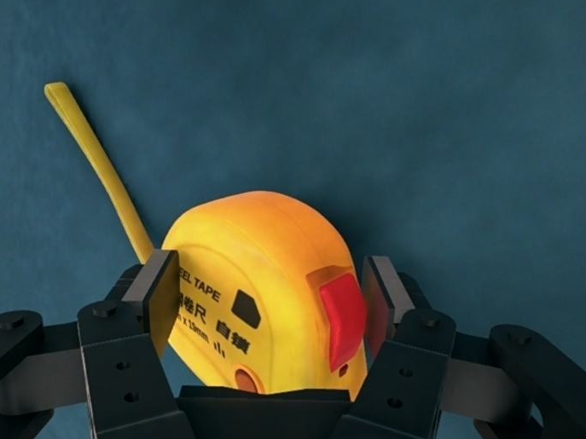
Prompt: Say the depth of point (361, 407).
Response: 7.8 cm

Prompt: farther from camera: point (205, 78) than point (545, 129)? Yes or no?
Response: yes

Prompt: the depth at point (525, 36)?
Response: 14.4 cm

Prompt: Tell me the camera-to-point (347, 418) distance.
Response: 7.2 cm

